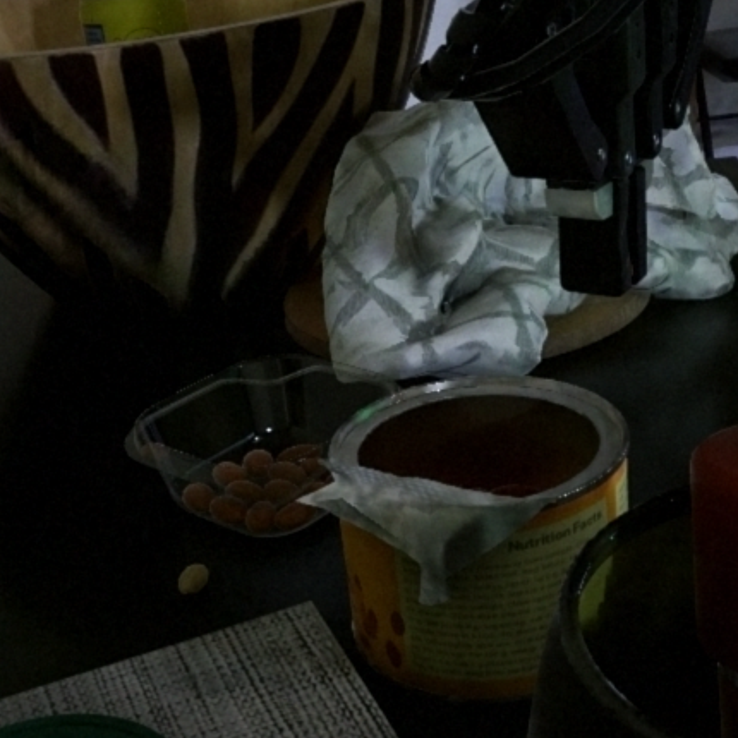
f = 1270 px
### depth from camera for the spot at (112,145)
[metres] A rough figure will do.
approximately 0.56 m

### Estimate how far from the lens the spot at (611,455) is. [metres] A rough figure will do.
approximately 0.35 m

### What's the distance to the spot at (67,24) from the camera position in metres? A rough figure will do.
approximately 0.79 m

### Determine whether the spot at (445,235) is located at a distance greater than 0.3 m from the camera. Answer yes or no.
yes

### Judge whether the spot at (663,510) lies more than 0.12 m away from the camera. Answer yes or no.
yes

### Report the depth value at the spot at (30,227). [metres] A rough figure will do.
approximately 0.62 m

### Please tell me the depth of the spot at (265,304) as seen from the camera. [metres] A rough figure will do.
approximately 0.67 m

